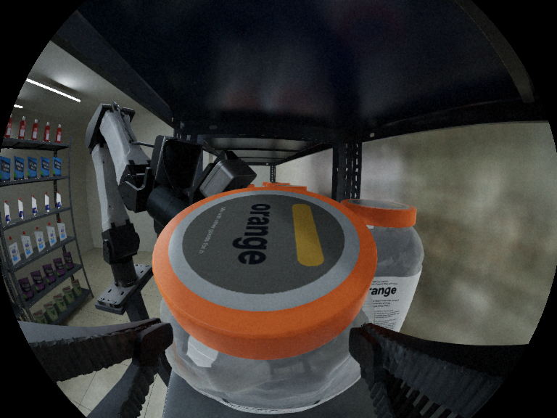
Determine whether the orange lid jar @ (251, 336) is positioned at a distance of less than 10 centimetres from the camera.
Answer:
Yes.
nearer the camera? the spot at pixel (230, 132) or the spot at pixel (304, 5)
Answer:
The spot at pixel (304, 5).
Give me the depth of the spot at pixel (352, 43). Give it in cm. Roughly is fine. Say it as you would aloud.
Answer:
Eleven centimetres.
